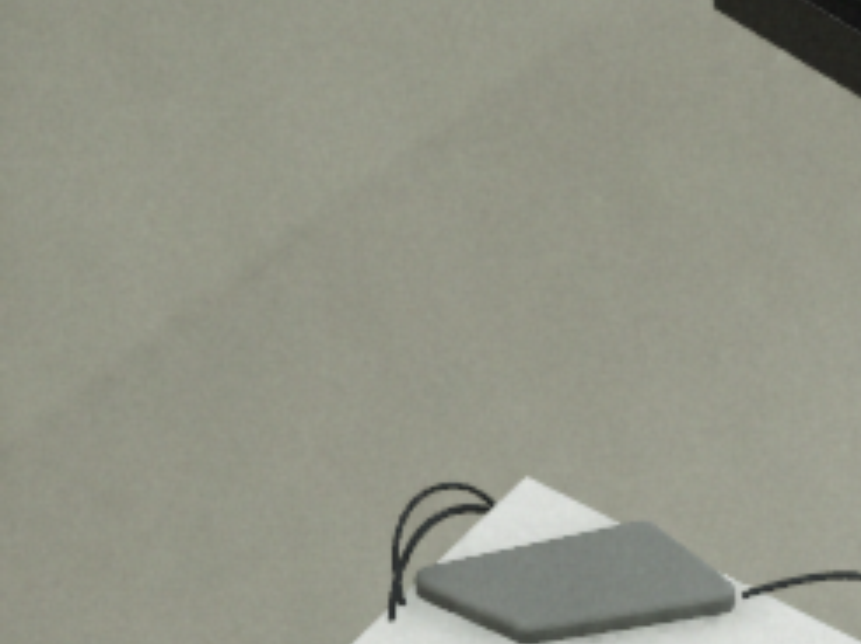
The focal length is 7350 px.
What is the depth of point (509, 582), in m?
2.06
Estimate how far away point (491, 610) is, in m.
2.06
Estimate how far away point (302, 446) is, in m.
3.10
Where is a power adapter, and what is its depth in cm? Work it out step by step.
Pixel: (561, 579)
Opposite edges: (438, 606), (708, 563)
Apparent size = √((708 − 438)² + (606 − 563)²) = 273 px
Actual size ≈ 7.7 cm
Distance = focal length × actual size ÷ apparent size = 7350 × 7.7 ÷ 273 = 207.3 cm
